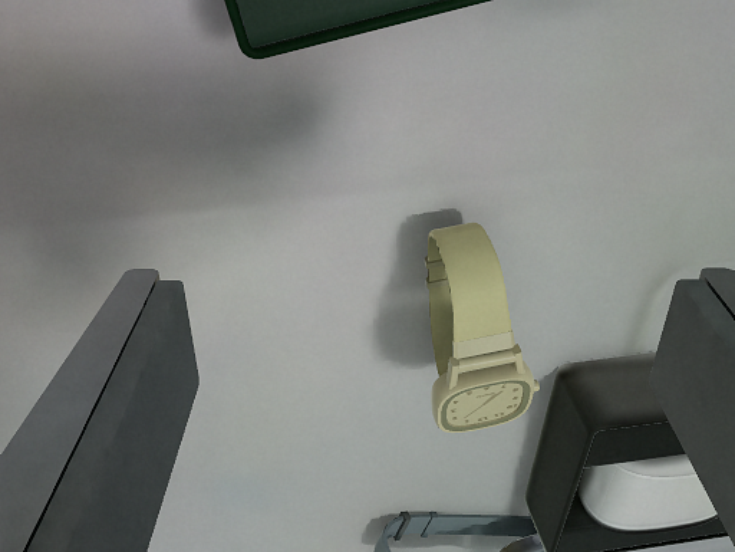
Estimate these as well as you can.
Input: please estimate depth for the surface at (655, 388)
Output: 9.4 cm.
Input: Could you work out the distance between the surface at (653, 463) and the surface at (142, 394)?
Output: 27.3 cm.
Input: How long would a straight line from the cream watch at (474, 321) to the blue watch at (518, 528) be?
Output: 21.2 cm.
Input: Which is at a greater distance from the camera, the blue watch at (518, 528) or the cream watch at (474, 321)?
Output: The blue watch.
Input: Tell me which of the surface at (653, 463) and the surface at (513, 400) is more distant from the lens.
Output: The surface at (653, 463).
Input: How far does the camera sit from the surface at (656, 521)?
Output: 30.9 cm.
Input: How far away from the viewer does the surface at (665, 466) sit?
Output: 29.2 cm.
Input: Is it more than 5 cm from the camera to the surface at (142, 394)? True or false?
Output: True.
